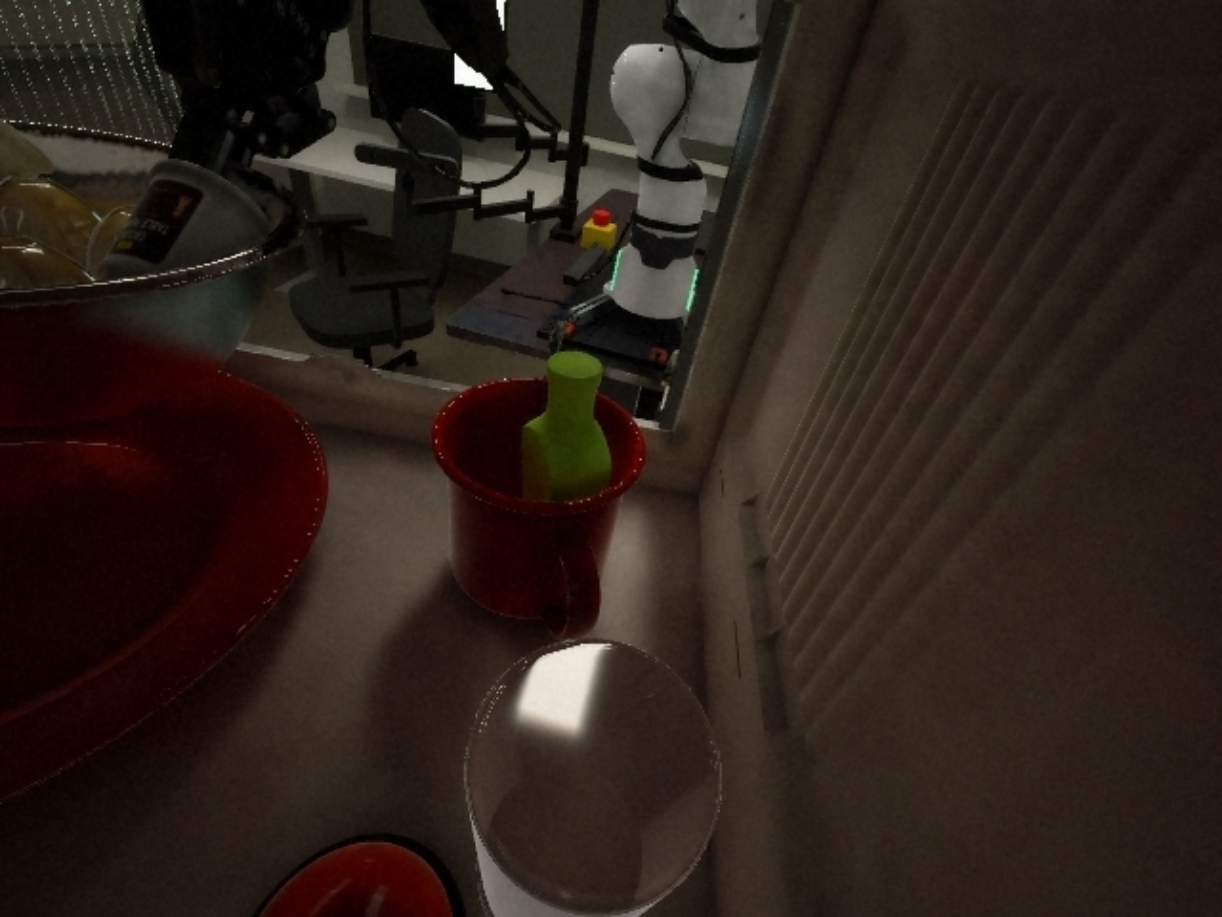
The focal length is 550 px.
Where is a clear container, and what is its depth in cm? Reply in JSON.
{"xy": [590, 747], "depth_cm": 14.0}
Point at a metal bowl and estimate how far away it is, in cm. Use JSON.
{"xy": [140, 329], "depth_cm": 19.3}
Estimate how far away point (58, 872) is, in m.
0.169
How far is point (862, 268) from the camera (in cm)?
18.5
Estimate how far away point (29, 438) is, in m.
0.281
